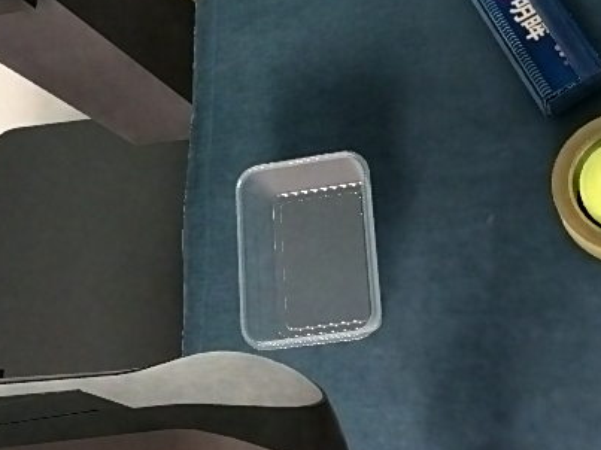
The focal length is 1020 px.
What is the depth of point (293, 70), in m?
0.869
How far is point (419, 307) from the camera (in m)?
0.775
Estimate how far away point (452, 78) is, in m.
0.829
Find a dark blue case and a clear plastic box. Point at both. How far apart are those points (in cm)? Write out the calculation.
Dark blue case: at (537, 29), depth: about 78.5 cm
Clear plastic box: at (285, 260), depth: about 81.2 cm
Gap across the image: about 26.6 cm
Depth gap = 81.2 - 78.5 = 2.7 cm
Straight-line distance = sqrt(gap across the image^2 + depth gap^2) = sqrt(26.6^2 + 2.7^2) = 26.7 cm
